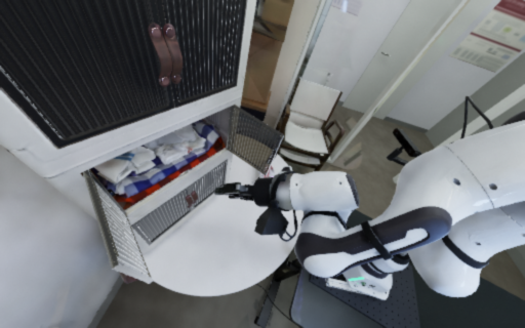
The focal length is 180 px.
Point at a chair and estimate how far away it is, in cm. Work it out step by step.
Position in the image: (312, 141)
Endpoints: (298, 152), (329, 88)
Size in the image = √((329 − 298)² + (152 − 88)²) = 71 px
True size ≈ 67.9 cm
Depth = focal length × true size / size in the image = 180 × 67.9 / 71 = 172.1 cm
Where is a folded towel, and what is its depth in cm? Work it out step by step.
Position in the image: (184, 150)
Endpoints: (161, 160), (199, 136)
Size in the image = √((199 − 161)² + (160 − 136)²) = 45 px
True size ≈ 16.4 cm
Depth = focal length × true size / size in the image = 180 × 16.4 / 45 = 65.6 cm
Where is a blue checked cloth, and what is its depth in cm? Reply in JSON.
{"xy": [124, 191], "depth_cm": 48.9}
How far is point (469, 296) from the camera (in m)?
0.83
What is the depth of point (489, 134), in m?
0.25
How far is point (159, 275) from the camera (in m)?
0.65
